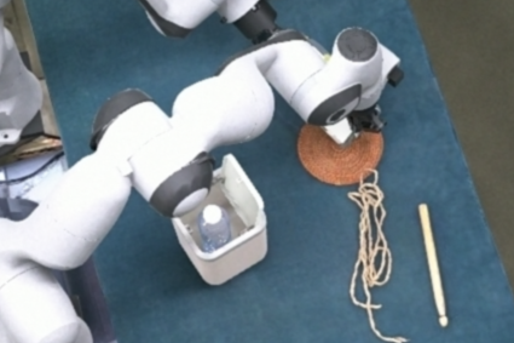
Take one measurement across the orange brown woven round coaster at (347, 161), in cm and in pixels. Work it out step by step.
Actual size ≈ 15.4 cm
Opposite edges: (297, 151), (379, 161)
Apparent size = √((379 − 297)² + (161 − 151)²) = 83 px
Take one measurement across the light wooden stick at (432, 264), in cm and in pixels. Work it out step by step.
Actual size ≈ 23.8 cm
Opposite edges: (422, 203), (444, 327)
Apparent size = √((444 − 422)² + (327 − 203)²) = 126 px
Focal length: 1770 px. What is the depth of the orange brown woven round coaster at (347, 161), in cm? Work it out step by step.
Depth = focal length × actual size / apparent size = 1770 × 15.4 / 83 = 328.4 cm
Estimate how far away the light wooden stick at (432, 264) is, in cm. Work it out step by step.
Depth = focal length × actual size / apparent size = 1770 × 23.8 / 126 = 334.3 cm
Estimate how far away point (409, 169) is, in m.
3.309
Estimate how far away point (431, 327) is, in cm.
320.4
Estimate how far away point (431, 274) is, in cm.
322.6
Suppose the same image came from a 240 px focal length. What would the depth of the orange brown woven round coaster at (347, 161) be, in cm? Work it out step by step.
Depth = focal length × actual size / apparent size = 240 × 15.4 / 83 = 44.5 cm
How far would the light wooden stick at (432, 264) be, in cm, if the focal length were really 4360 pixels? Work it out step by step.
Depth = focal length × actual size / apparent size = 4360 × 23.8 / 126 = 823.6 cm
